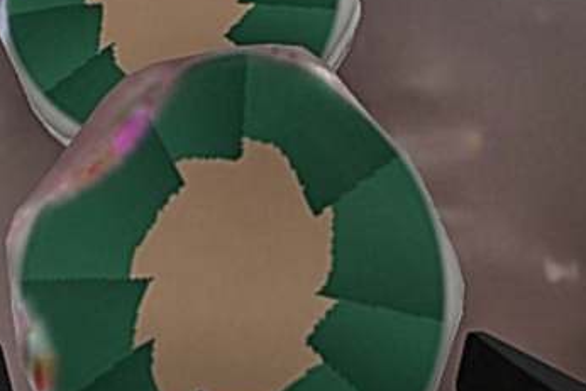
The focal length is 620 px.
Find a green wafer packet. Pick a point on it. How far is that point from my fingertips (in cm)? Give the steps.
Where the fingertips would meet: at (237, 363), depth ≈ 11.7 cm
Green wafer packet: at (243, 349), depth ≈ 11.2 cm
Ahead = object depth - fingertip depth = 11.2 - 11.7 = -0.5 cm
Right of the fingertips ≈ 0.1 cm
Down from the fingertips ≈ -0.3 cm
Total distance = √(ahead² + right² + down²) = √((-0.5)² + 0.1² + (-0.3)²) = 0.6 cm
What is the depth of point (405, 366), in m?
0.109
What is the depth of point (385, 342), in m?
0.111
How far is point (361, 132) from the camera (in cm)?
12.4
